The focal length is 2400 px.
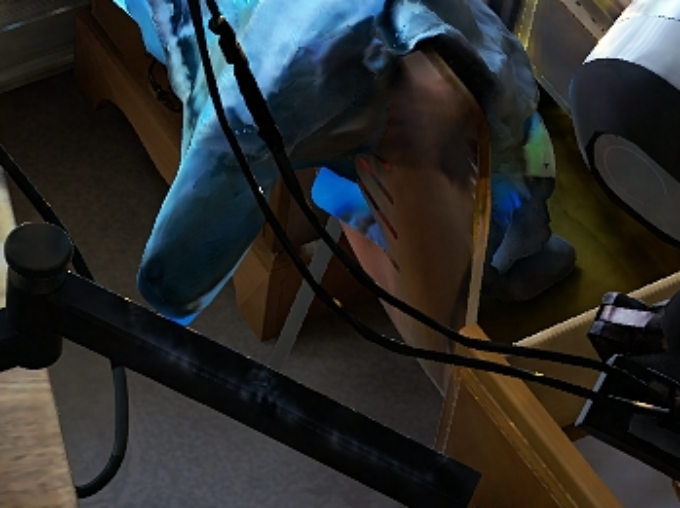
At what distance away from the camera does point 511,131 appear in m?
1.541

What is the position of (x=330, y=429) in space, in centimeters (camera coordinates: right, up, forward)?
(-0.4, -7.1, 98.0)

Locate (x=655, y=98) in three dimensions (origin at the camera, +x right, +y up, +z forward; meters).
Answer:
(0.131, 0.065, 0.994)

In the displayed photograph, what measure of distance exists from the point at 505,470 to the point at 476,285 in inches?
9.04

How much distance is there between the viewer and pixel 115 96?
2417mm

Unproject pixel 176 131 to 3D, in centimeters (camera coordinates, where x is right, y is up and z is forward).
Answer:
(-15.9, 11.9, 232.9)

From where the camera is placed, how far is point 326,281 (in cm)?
229.6

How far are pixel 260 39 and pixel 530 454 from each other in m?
0.323

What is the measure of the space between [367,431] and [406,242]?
66.0 centimetres

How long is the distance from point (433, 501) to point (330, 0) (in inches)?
21.17

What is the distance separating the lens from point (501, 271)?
1648 millimetres

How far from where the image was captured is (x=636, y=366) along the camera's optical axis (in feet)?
3.576

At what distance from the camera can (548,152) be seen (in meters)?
1.588

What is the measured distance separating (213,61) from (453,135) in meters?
0.173

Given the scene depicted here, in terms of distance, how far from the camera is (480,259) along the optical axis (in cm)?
156.3

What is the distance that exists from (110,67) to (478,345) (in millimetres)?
1394

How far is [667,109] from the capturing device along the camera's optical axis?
0.992m

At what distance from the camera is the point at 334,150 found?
1.612 meters
